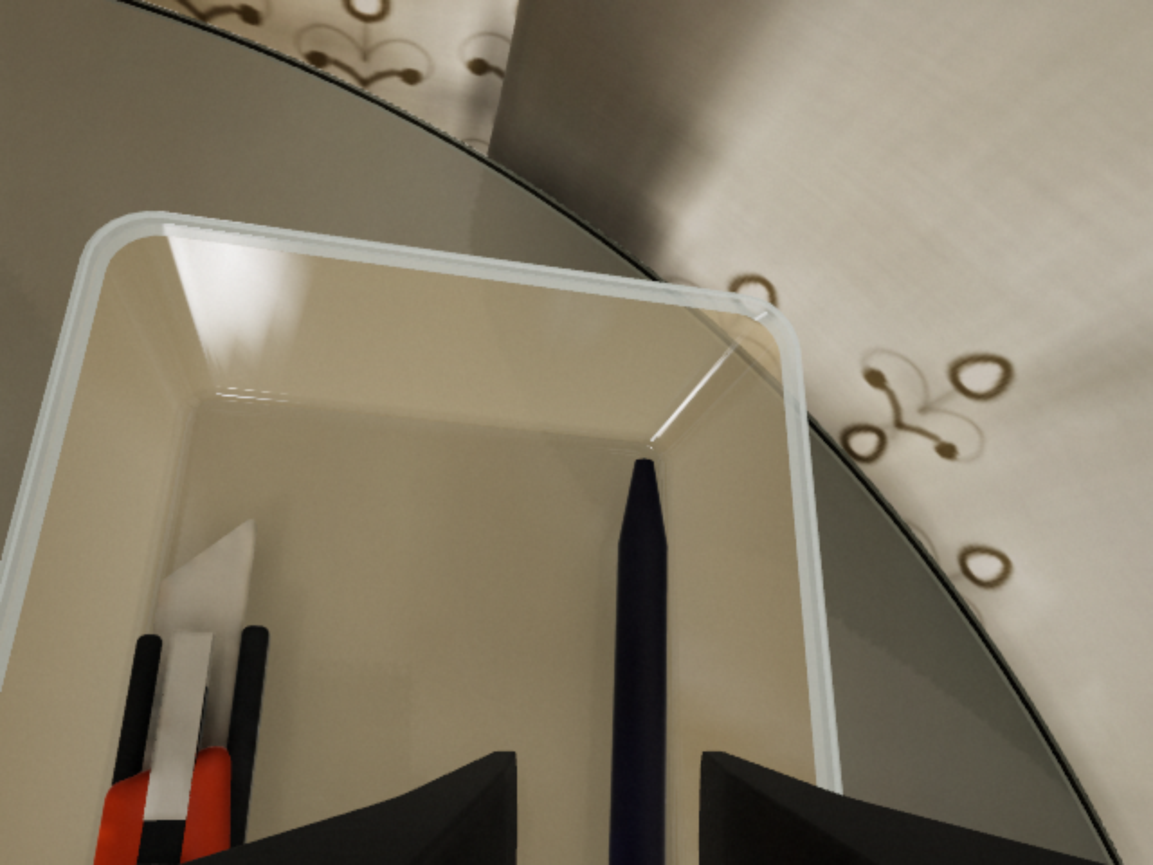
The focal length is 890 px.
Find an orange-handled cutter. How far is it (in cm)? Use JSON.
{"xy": [182, 694], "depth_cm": 14.0}
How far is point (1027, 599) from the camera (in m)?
0.188
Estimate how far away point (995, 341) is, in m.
0.162
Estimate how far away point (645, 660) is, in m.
0.162
